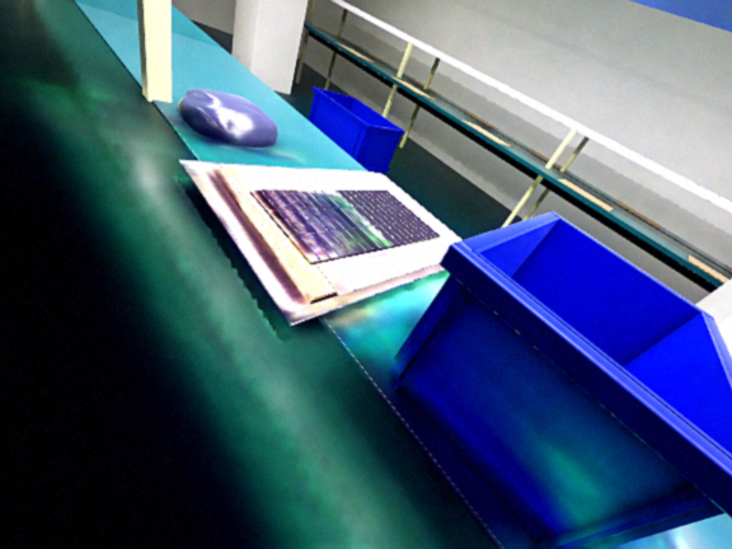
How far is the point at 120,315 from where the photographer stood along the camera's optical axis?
0.960 ft

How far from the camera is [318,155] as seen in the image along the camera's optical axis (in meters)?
0.72

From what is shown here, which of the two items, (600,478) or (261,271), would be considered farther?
(261,271)

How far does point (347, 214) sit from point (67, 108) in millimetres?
447

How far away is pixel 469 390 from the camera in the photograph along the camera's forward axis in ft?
0.85

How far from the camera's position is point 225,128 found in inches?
23.19

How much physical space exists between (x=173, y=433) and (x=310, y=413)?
9.9 cm

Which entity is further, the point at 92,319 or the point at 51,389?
the point at 92,319

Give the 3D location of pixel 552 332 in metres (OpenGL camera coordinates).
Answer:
(0.122, -0.037, -0.186)

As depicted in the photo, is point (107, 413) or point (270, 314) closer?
point (107, 413)

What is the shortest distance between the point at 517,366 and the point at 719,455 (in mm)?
111

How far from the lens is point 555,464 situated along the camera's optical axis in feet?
0.72

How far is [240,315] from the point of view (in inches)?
13.08

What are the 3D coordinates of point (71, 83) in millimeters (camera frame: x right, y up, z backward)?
(-493, 327, -579)

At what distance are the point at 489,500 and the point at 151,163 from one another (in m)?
0.60

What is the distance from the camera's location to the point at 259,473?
23.4 centimetres

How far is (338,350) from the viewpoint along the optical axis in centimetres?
33.9
